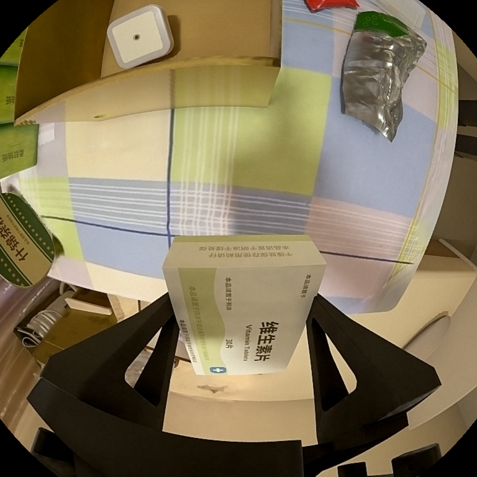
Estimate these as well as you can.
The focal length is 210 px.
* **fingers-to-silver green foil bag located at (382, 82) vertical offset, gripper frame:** up: 151 mm
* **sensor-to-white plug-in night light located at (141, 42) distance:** 122 mm
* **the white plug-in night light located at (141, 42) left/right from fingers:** left: 105 mm
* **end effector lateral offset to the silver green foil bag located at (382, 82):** right: 131 mm
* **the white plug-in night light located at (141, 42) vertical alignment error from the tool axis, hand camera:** up: 192 mm
